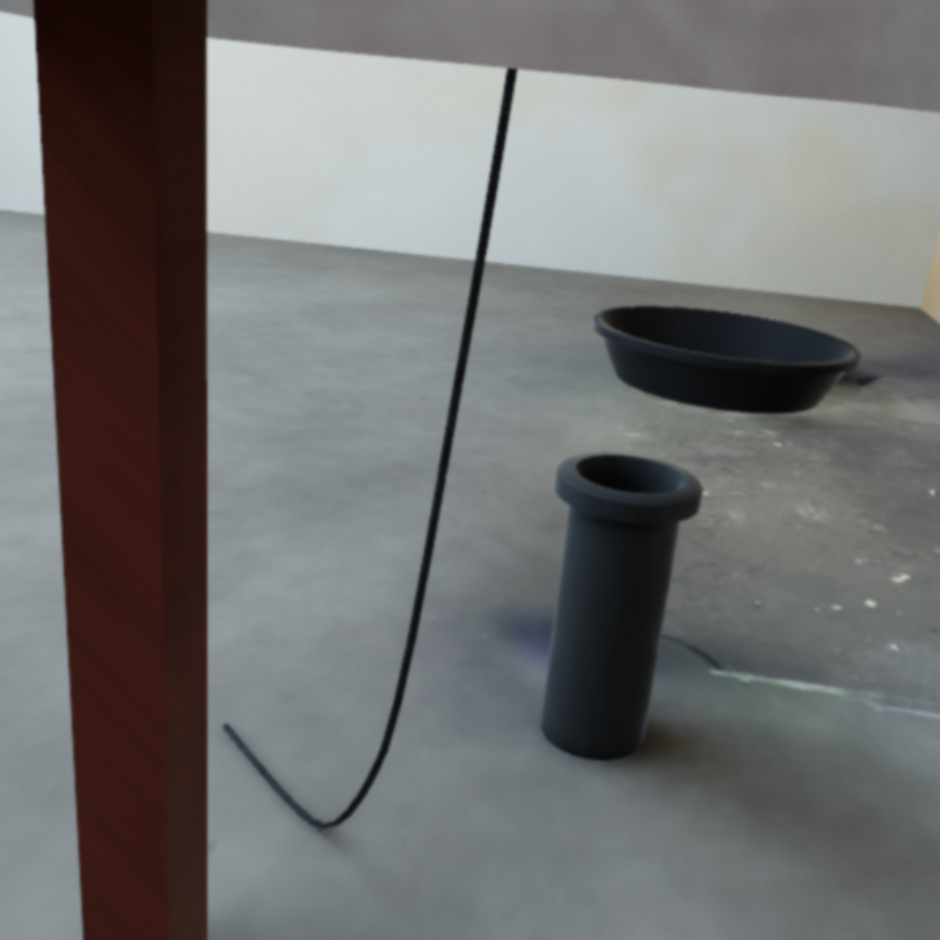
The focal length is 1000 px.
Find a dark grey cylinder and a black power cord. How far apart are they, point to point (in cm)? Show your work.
Dark grey cylinder: at (599, 722), depth ≈ 87.9 cm
Black power cord: at (485, 226), depth ≈ 57.9 cm
Difference in the image plane ≈ 37.3 cm
Depth difference = 87.9 - 57.9 = 30.0 cm
Distance = √(difference in the image plane² + depth difference²) = √(37.3² + 30.0²) = 47.9 cm
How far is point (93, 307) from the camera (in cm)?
48.2
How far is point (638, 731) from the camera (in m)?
0.902
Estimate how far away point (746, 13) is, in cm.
49.6
